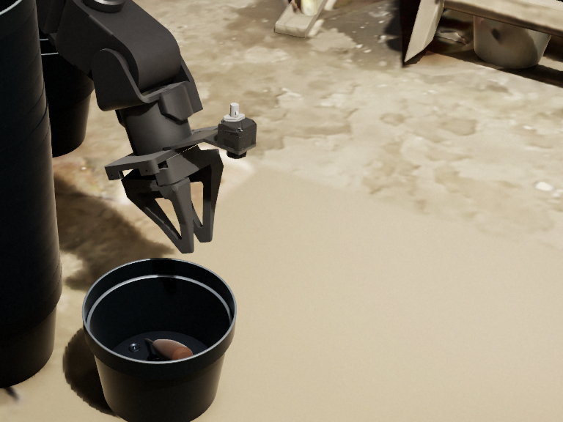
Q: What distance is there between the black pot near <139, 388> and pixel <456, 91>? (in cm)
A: 78 centimeters
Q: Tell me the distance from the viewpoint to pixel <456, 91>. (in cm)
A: 153 centimeters
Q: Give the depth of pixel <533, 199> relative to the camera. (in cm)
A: 132 centimeters
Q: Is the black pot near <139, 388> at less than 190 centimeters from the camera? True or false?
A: True
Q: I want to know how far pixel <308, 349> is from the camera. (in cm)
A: 108 centimeters
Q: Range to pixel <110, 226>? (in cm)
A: 123 centimeters
